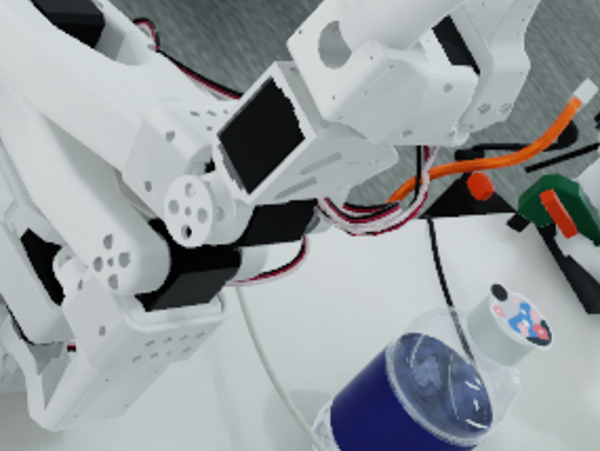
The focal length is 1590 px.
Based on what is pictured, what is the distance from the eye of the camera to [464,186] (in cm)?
95.3

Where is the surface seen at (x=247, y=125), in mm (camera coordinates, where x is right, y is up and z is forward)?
(-17, 32, 504)

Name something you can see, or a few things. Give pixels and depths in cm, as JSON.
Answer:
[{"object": "water bottle", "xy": [367, 430], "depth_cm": 70.1}]

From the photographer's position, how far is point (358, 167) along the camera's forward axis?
0.518 meters

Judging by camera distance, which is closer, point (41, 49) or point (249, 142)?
point (249, 142)

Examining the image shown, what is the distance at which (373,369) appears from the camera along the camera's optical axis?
705mm

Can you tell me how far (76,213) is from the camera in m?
0.567

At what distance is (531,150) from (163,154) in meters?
0.425

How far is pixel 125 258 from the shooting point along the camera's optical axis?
55.5 centimetres

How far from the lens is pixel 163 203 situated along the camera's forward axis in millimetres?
548

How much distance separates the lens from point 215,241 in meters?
0.532

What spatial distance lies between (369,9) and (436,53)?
0.030 m

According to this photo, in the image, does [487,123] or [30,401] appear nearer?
[487,123]

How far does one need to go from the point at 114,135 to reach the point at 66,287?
0.078 meters

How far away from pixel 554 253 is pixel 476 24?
1.586ft

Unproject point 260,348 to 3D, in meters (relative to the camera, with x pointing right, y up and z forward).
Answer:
(-0.018, -0.055, 0.717)

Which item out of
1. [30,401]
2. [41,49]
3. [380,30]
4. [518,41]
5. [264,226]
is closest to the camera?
[380,30]

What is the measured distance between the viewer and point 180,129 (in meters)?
0.544
